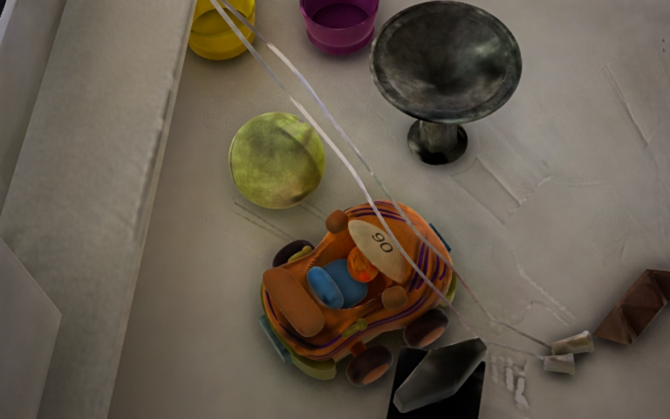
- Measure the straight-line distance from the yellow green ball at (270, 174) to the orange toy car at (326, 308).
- 0.097 m
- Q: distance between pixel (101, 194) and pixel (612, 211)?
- 0.334 m
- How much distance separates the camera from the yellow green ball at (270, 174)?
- 0.545 m
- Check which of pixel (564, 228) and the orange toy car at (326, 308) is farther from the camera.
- pixel (564, 228)
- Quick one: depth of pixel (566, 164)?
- 0.604 m
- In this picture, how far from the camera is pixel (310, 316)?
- 0.489 m
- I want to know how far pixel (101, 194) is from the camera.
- 0.519 m
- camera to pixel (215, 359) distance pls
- 0.544 m
